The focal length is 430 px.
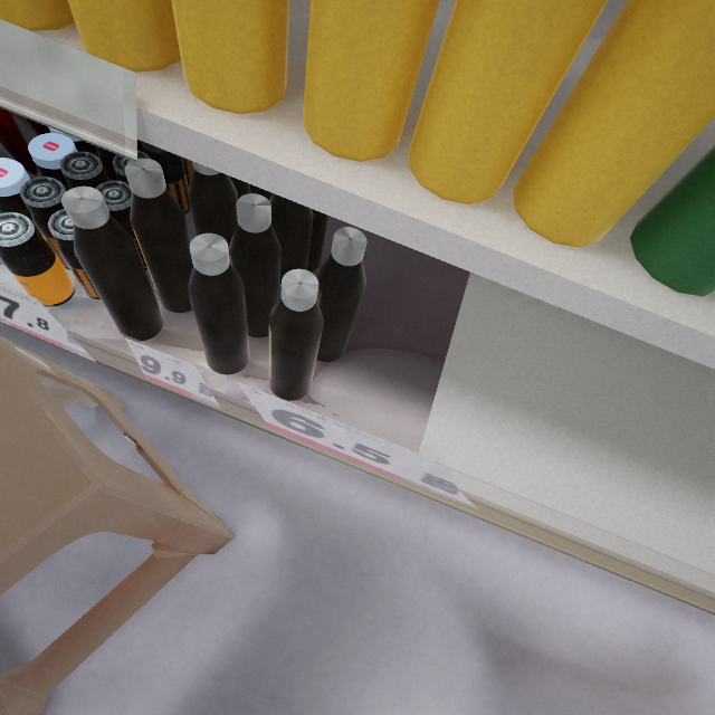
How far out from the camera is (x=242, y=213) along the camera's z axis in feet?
1.23

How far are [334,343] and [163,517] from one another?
0.24m

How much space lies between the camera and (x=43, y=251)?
0.45m

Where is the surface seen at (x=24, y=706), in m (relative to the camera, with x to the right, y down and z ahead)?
(-0.309, 0.323, 0.400)

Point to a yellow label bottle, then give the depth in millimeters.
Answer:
(49,285), 475 millimeters

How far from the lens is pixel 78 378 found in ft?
1.57

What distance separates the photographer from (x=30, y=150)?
18.95 inches

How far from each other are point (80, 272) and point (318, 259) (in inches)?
10.88

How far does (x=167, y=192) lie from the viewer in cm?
40.1

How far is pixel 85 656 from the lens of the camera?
43.4cm

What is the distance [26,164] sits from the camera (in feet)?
1.86

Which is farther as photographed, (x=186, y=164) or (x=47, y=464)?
(x=186, y=164)

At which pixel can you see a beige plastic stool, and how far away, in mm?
(86, 496), 285 mm

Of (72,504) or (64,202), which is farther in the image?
(64,202)

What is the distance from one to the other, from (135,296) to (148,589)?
0.999ft

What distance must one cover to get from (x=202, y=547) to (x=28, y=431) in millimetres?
260

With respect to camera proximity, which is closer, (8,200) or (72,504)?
(72,504)

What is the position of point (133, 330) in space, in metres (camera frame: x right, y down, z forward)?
(-0.248, -0.030, 0.479)

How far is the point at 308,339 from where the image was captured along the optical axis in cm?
38.6
